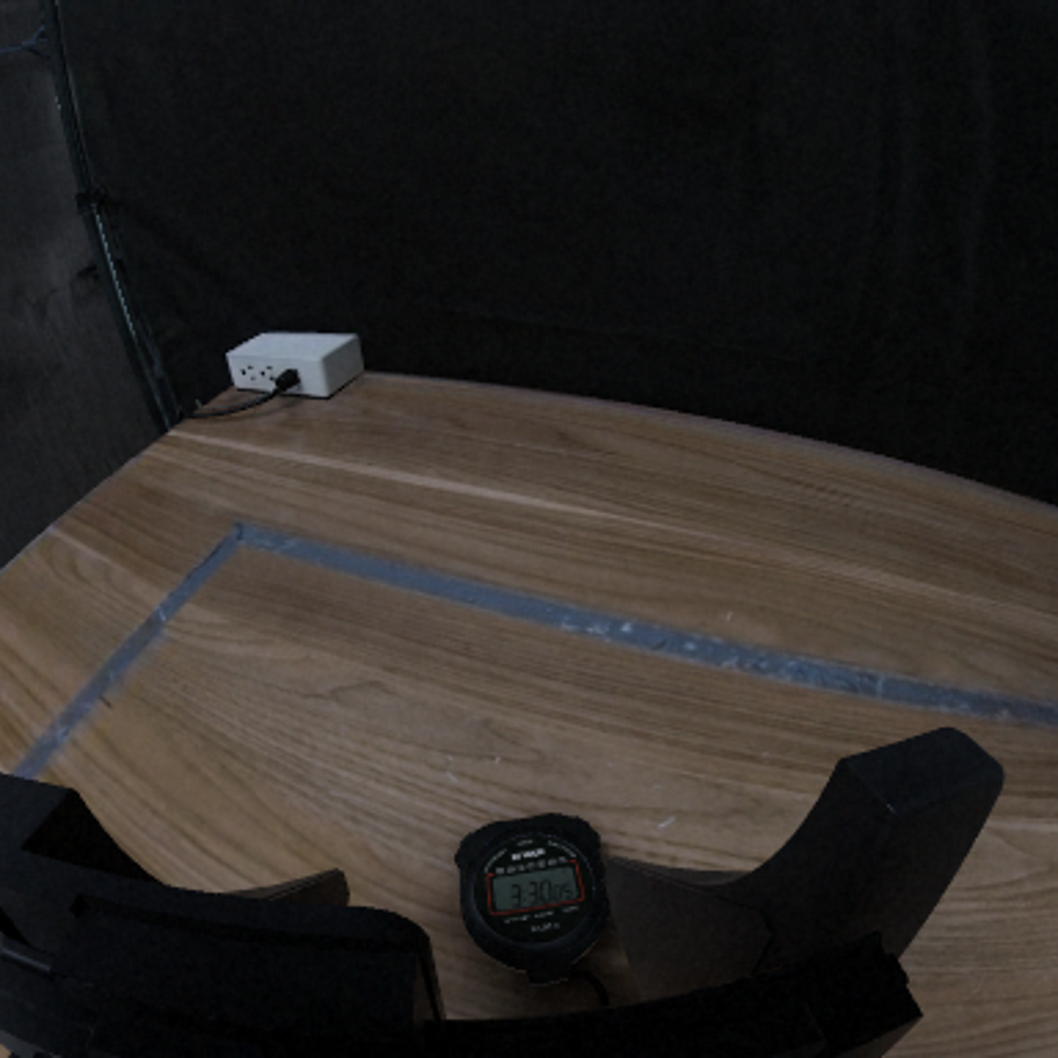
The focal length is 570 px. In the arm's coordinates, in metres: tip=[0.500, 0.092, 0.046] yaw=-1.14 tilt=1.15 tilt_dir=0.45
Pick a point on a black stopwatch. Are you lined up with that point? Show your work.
Black stopwatch: pixel (555, 921)
Spot straight below the gripper: (487, 920)
Error right in the picture ≈ 0.025 m
Error up in the picture ≈ -0.003 m
Picture right, in the arm's axes = (cos(yaw), sin(yaw)) = (cos(-1.14), sin(-1.14)) = (0.418, -0.909)
Picture up, in the arm's axes = (-sin(yaw), cos(yaw)) = (0.909, 0.418)
Move = error right × picture right + error up × picture up = 0.025 × (0.418, -0.909) + (-0.003) × (0.909, 0.418) = (0.008, -0.024) m
New position = tip + move = (0.500, 0.092) + (0.008, -0.024) = (0.508, 0.068) m
Length of the move = √(0.008² + (-0.024)²) = 0.025 m
Lined up (within 0.02 m)? 0.025 ≥ 0.02, so no
